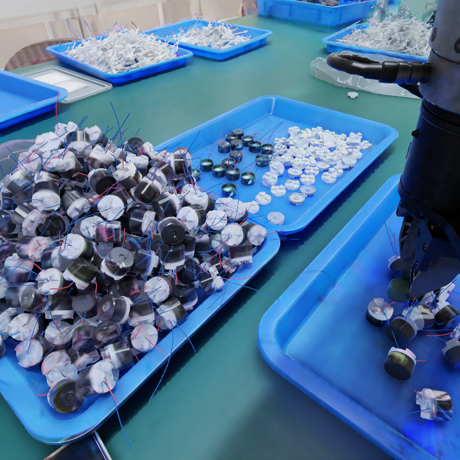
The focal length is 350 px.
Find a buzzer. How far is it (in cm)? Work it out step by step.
Position in the image: (169, 235)
Edges: (165, 218), (178, 243)
Span in pixels = sqrt((178 - 165)**2 + (243 - 218)**2) = 28 px
Real span ~ 2.3 cm
Distance from the camera = focal length * real span / span in pixels = 350 * 2.3 / 28 = 28.7 cm
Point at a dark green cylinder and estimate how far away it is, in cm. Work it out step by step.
Position in the image: (393, 290)
Edges: (396, 301), (404, 279)
Span in pixels = sqrt((404 - 396)**2 + (301 - 279)**2) = 23 px
Real span ~ 2.1 cm
Distance from the camera = focal length * real span / span in pixels = 350 * 2.1 / 23 = 32.0 cm
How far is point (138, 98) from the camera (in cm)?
73.2
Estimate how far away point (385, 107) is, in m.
0.68
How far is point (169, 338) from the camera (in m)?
0.27
